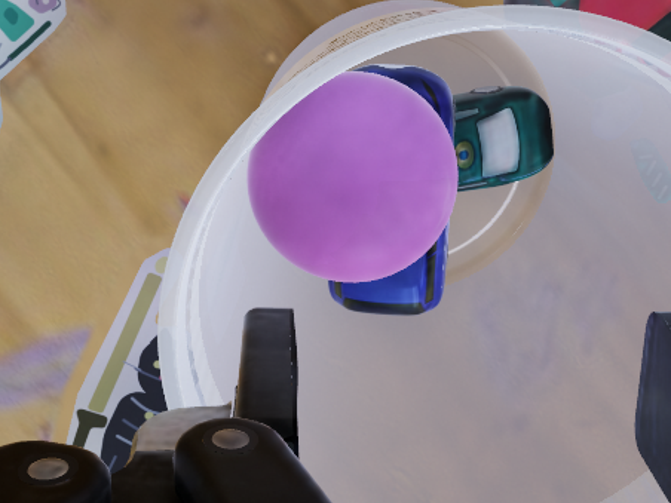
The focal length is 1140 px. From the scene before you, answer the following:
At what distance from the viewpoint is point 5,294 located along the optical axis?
339 mm

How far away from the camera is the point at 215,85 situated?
0.322 meters

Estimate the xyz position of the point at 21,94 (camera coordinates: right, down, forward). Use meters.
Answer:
(-0.089, -0.045, 0.320)

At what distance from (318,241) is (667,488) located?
0.361 ft

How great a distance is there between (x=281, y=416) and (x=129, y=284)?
0.218 meters

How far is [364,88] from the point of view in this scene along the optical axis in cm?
25.2

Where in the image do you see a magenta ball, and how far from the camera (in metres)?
(367, 214), 0.246 metres

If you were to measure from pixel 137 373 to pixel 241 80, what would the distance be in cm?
9.7

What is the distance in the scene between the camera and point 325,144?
0.803ft

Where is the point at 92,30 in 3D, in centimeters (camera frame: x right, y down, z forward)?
(-6.8, -6.2, 31.5)

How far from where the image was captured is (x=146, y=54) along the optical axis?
12.52 inches

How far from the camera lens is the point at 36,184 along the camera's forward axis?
0.329 metres

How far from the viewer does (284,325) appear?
15.4 centimetres

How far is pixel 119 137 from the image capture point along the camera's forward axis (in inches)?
12.81
